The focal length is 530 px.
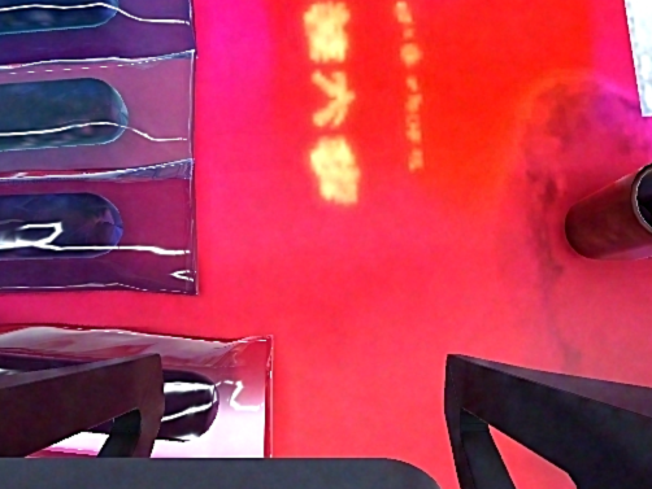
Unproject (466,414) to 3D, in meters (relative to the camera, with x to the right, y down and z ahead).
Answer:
(0.029, 0.034, 0.107)

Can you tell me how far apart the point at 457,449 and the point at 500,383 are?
3.2 cm

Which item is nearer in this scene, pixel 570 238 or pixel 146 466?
pixel 146 466

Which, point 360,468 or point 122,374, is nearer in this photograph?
point 360,468

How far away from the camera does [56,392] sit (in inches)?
3.08

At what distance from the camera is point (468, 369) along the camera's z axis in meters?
0.101

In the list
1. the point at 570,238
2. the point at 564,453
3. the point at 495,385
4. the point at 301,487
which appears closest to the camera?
the point at 301,487

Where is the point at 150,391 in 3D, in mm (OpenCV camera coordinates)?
(-37, 31, 114)

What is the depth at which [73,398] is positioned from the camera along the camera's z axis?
0.083 meters

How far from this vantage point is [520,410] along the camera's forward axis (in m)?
0.077

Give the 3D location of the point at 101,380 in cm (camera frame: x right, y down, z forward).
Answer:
(-3.8, 2.3, 9.2)

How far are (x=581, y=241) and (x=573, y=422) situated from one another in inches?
5.34

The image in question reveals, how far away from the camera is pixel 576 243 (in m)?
0.186

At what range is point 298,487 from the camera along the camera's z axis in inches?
1.56

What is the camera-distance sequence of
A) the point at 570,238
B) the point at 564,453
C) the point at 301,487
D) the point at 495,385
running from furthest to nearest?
the point at 570,238
the point at 495,385
the point at 564,453
the point at 301,487

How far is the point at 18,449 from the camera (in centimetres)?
7.0

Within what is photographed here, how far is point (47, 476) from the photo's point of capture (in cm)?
4.1

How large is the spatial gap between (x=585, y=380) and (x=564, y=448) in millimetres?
13

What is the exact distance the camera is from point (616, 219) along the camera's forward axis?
156 millimetres

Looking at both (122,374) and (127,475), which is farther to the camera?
(122,374)

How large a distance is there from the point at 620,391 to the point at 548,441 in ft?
0.036

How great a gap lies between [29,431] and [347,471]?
52 mm

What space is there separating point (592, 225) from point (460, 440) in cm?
9.8
